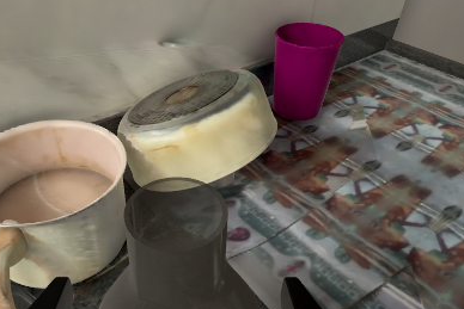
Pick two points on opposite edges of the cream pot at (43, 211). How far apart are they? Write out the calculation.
Real size ≈ 19.0 cm
Edge pixels: (21, 125), (77, 282)
Size in pixels = √((77 − 21)² + (282 − 125)²) = 167 px
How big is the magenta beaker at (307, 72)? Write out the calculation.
Real size ≈ 15.9 cm
Edge pixels: (306, 120), (310, 22)
Size in pixels = √((310 − 306)² + (120 − 22)²) = 98 px
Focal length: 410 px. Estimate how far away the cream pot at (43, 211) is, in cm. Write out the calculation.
Distance from the camera = focal length × real size / size in pixels = 410 × 19.0 / 167 = 46.6 cm
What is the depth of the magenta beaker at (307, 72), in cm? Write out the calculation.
Distance from the camera = focal length × real size / size in pixels = 410 × 15.9 / 98 = 66.5 cm
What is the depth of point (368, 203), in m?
0.530
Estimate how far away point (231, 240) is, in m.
0.467
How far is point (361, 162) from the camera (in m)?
0.594
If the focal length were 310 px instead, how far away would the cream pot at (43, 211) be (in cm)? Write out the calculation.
Distance from the camera = focal length × real size / size in pixels = 310 × 19.0 / 167 = 35.3 cm
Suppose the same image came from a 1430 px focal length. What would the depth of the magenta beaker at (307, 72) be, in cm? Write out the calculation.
Distance from the camera = focal length × real size / size in pixels = 1430 × 15.9 / 98 = 232.0 cm
